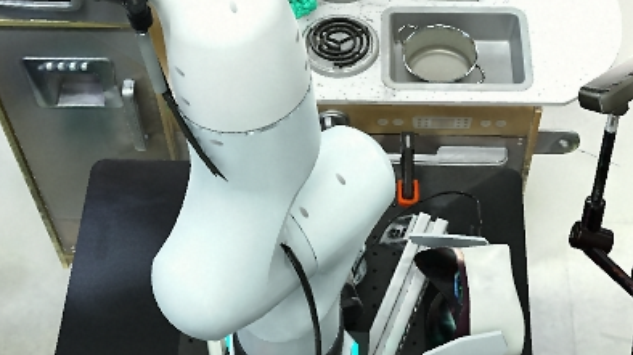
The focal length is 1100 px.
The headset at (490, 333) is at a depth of 1.2 meters.
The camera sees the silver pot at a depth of 1.9 meters.
